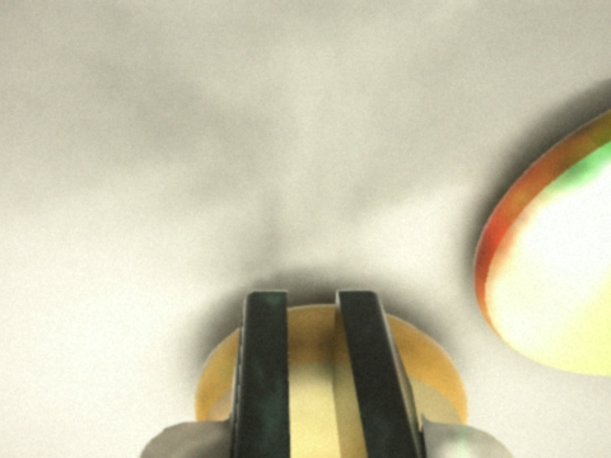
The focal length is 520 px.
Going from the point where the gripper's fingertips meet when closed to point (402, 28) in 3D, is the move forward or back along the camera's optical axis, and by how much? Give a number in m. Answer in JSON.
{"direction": "back", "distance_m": 0.019}

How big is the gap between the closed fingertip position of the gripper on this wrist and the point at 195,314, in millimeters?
33

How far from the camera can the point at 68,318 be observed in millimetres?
115

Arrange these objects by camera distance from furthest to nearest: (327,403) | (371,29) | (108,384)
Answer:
(108,384)
(327,403)
(371,29)

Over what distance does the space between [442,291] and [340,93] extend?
0.167ft

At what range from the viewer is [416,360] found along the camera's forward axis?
0.102 m

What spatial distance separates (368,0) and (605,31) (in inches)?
1.35

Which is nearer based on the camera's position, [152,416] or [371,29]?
[371,29]

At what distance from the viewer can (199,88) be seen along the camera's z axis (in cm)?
8.0

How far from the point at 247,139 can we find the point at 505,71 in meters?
0.041

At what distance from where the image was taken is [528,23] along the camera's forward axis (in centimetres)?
7.5

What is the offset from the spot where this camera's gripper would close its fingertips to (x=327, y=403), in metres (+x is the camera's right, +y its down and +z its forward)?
(0.003, 0.015, 0.008)

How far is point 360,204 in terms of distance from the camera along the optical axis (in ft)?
0.313

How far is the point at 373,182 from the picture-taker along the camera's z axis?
0.092 metres

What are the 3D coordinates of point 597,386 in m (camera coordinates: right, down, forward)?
(0.073, 0.039, 0.134)

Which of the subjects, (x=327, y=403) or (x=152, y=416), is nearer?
(x=327, y=403)

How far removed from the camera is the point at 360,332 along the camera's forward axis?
0.079 metres

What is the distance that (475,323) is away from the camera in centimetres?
11.8

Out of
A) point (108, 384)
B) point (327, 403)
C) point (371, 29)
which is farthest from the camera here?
point (108, 384)

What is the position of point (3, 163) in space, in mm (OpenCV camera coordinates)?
(-52, -11, 88)

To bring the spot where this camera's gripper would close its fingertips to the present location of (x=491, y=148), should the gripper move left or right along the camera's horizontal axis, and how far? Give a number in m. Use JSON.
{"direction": "right", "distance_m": 0.030}

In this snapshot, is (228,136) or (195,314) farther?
(195,314)

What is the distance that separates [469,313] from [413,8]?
68mm

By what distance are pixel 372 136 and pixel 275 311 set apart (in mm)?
33

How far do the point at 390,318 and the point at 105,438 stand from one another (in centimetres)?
9.6

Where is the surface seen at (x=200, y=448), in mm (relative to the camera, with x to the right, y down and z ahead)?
(-13, 27, 63)

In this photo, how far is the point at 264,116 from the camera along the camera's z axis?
84 mm
